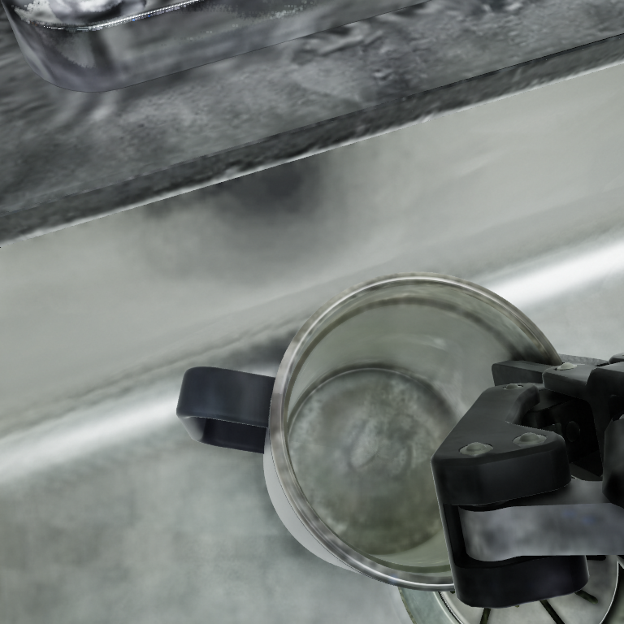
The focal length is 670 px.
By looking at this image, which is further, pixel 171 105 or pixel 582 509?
pixel 171 105

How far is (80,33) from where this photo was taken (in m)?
0.170

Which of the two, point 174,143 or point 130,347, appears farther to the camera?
point 130,347

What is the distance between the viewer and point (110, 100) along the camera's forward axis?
18.6 centimetres

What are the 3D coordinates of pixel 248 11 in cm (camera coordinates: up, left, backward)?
(8.2, 1.7, -18.2)

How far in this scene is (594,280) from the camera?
0.326 m

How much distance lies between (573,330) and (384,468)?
122mm

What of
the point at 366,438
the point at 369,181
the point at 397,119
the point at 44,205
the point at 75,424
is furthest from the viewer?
the point at 75,424

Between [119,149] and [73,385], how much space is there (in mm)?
134

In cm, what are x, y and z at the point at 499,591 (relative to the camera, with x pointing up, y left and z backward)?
(-4.8, -3.3, -11.6)

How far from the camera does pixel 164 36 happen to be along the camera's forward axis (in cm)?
17.9

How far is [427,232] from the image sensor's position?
274 mm

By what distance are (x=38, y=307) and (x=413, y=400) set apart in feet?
0.487

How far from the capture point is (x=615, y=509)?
0.108 meters

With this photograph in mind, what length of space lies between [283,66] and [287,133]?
0.024 metres

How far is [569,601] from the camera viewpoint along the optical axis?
0.953 feet

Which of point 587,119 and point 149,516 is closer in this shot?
point 587,119

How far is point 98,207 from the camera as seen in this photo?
18.2 cm

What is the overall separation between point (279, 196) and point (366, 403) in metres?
0.101

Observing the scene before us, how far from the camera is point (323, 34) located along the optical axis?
197 mm

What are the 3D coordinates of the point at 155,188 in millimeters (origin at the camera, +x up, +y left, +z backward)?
(34, 43, -184)

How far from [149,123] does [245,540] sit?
0.585ft

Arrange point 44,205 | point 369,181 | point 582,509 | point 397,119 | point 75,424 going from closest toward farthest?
point 582,509 < point 44,205 < point 397,119 < point 369,181 < point 75,424
